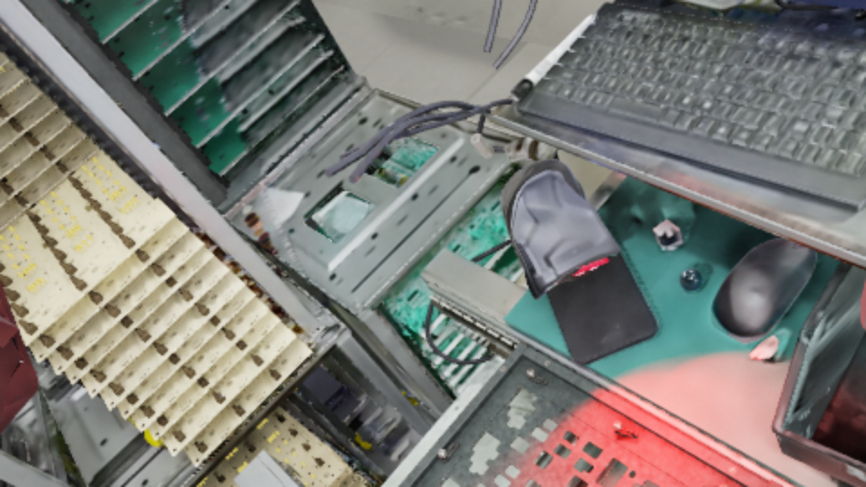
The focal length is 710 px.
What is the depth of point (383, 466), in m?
1.372
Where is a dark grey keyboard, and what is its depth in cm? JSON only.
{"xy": [830, 87], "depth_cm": 50.4}
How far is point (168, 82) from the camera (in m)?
1.041
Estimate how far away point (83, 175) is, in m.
0.750
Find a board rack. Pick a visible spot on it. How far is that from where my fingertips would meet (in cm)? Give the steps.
Where the fingertips would meet: pixel (447, 285), depth ≈ 7.3 cm
Board rack: pixel (156, 172), depth ≈ 64.4 cm
Ahead = object depth - fingertip depth = 64.4 - 7.3 = 57.1 cm
Right of the fingertips ≈ -29.0 cm
Down from the fingertips ≈ -11.0 cm
Distance = √(ahead² + right² + down²) = √(57.1² + (-29.0)² + (-11.0)²) = 65.0 cm
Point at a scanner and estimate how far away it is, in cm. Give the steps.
Location: (572, 240)
Opposite edges: (527, 283), (613, 239)
Size in pixels = √((613 - 527)² + (283 - 239)²) = 97 px
True size ≈ 7.1 cm
Depth = focal length · true size / size in pixels = 710 · 7.1 / 97 = 52.0 cm
